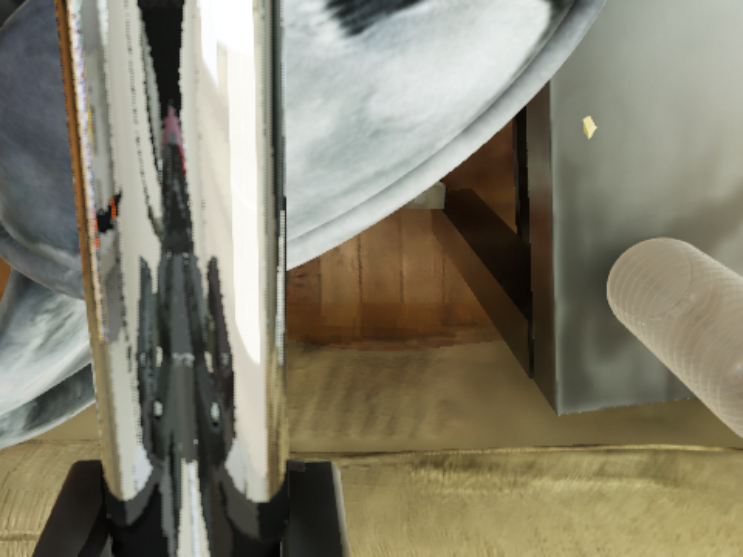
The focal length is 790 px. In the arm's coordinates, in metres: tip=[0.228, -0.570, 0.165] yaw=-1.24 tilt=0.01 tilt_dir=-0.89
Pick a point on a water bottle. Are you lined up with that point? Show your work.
Water bottle: pixel (726, 372)
Going straight down, the gripper lands at: (240, 281)
Offset right in the image ≈ 0.223 m
Offset up in the image ≈ -0.106 m
Image right, in the arm's axes = (cos(yaw), sin(yaw)) = (cos(-1.24), sin(-1.24)) = (0.325, -0.946)
Image up, in the arm's axes = (-sin(yaw), cos(yaw)) = (0.946, 0.325)
Move = offset right × image right + offset up × image up = 0.223 × (0.325, -0.946) + (-0.106) × (0.946, 0.325) = (-0.028, -0.245) m
Goal = tip + move = (0.228, -0.570) + (-0.028, -0.245) = (0.200, -0.815) m
Distance to move = √((-0.028)² + (-0.245)²) = 0.247 m
Lined up (within 0.02 m)? 0.247 ≥ 0.02, so no
